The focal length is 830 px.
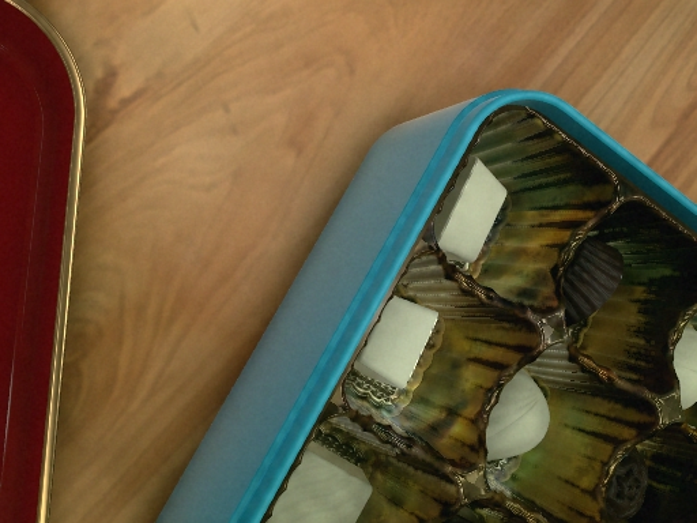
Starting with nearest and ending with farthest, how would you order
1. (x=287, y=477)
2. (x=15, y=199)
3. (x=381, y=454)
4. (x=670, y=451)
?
1. (x=287, y=477)
2. (x=15, y=199)
3. (x=381, y=454)
4. (x=670, y=451)

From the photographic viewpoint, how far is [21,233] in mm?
208

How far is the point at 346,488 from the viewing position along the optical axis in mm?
221

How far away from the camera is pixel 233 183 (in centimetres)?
23.1

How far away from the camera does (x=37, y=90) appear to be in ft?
0.68

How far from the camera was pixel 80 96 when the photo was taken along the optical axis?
195 millimetres

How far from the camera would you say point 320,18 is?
0.784 feet

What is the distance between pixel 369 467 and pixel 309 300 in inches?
2.24

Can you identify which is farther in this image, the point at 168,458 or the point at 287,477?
the point at 168,458

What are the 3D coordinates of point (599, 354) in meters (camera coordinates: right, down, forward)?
(0.076, 0.028, 0.249)

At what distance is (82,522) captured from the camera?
21.8cm

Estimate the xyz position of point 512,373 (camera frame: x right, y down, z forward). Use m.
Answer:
(0.042, 0.029, 0.211)

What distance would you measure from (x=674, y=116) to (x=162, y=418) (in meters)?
0.20

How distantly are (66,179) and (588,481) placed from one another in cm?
15.8

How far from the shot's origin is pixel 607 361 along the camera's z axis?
0.24 meters

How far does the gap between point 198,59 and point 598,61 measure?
132 mm

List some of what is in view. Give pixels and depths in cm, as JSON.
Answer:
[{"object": "blue chocolate box", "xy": [403, 154], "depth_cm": 21.2}]

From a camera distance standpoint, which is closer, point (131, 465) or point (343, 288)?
point (343, 288)
